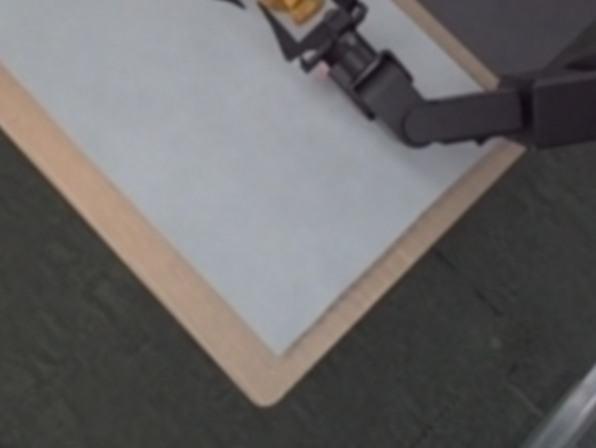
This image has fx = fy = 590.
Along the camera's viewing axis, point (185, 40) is 0.89m out.
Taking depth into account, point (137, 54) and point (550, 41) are 0.92m apart.
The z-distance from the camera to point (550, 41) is 1.28m.
